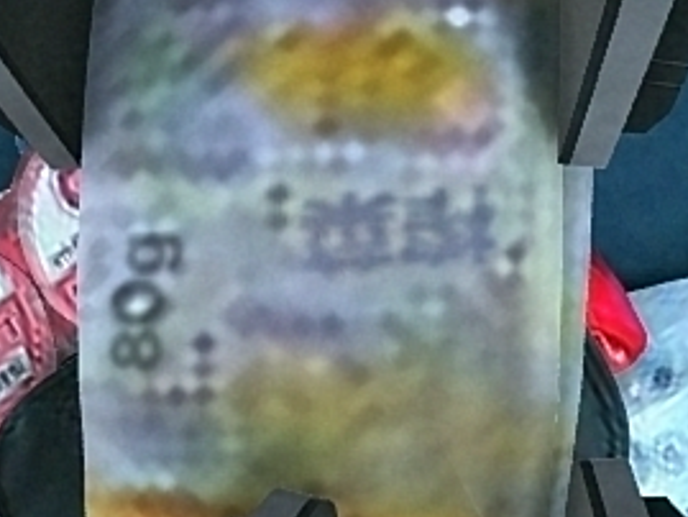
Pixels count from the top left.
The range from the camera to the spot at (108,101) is 9 cm.
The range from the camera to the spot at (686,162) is 27 cm.
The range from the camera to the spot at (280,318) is 9 cm.
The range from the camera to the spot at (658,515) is 8 cm.
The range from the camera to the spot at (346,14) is 9 cm.
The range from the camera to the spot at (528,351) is 9 cm.
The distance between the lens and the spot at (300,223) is 9 cm.
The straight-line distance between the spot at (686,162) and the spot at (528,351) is 22 cm.
